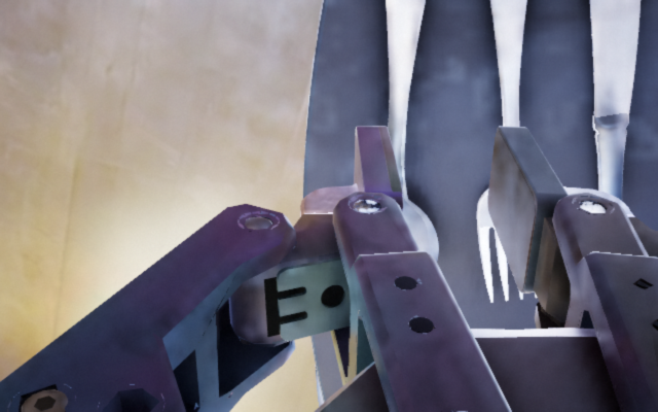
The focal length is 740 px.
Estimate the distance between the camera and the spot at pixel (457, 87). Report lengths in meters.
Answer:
approximately 0.266 m
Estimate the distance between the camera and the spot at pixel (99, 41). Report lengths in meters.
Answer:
approximately 1.009 m
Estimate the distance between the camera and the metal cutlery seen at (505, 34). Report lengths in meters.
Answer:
approximately 0.249 m
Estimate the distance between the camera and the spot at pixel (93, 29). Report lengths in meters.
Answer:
approximately 1.000 m
